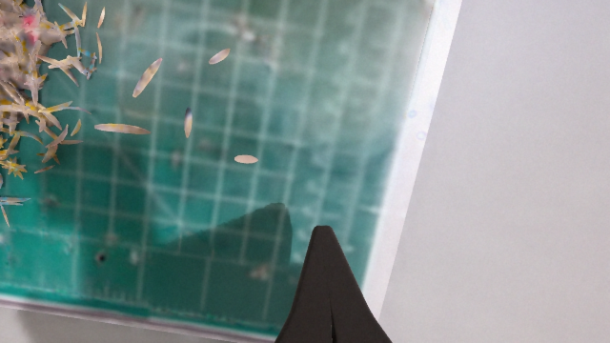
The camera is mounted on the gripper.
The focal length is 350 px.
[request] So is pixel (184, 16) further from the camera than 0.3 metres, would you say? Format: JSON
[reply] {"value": false}
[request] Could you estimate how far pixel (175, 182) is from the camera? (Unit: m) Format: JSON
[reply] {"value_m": 0.127}
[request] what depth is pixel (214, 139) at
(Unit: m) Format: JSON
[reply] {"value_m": 0.123}
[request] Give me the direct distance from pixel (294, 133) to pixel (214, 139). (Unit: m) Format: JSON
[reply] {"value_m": 0.028}
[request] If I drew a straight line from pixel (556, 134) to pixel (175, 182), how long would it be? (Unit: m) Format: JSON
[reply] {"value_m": 0.137}
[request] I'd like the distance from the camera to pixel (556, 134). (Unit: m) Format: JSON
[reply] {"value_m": 0.126}
